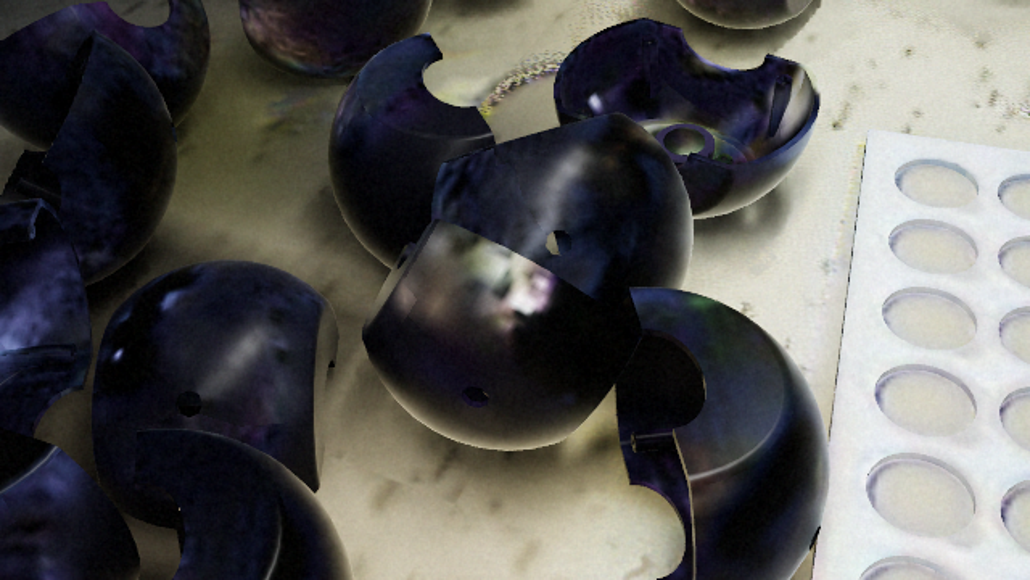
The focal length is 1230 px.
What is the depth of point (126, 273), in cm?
39.5
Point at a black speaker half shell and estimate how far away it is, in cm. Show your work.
Position in the image: (457, 340)
Edges: (381, 289), (596, 409)
Span in the image = √((596 − 381)² + (409 − 289)²) = 246 px
Real span ≈ 6.0 cm
Distance = focal length × real span ÷ span in the image = 1230 × 6.0 ÷ 246 = 30.0 cm
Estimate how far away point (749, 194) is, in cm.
37.9
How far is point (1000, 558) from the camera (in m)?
0.30
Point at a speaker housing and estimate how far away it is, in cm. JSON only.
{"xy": [105, 190], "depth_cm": 35.0}
